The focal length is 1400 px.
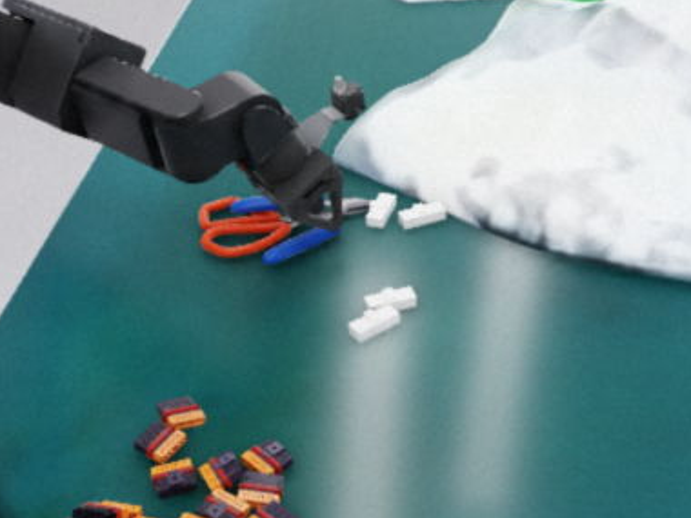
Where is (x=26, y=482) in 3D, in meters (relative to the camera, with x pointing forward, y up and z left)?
(1.190, -0.189, 0.269)

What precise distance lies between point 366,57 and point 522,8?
20.7 cm

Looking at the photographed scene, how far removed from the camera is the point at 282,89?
67.55 inches

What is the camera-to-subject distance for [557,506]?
3.721ft

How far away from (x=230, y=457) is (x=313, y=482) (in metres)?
0.073

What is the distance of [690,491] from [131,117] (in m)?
0.595

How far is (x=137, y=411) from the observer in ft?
4.117

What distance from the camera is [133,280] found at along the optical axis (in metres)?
1.414

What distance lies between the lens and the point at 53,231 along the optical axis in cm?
149.1

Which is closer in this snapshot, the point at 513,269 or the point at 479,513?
the point at 479,513

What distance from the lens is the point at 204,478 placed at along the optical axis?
1164 millimetres

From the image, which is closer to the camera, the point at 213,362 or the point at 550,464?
the point at 550,464

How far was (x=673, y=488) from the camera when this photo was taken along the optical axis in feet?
3.751

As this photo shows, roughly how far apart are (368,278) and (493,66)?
355 millimetres

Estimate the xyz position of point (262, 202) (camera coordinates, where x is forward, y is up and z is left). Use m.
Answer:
(1.475, 0.059, 0.087)

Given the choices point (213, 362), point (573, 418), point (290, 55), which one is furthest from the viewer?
point (290, 55)

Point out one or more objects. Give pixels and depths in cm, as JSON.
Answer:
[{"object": "white plastic bag", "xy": [599, 135], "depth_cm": 144.1}, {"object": "red scissors", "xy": [253, 226], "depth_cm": 146.4}]

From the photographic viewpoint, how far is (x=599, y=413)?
1.220m
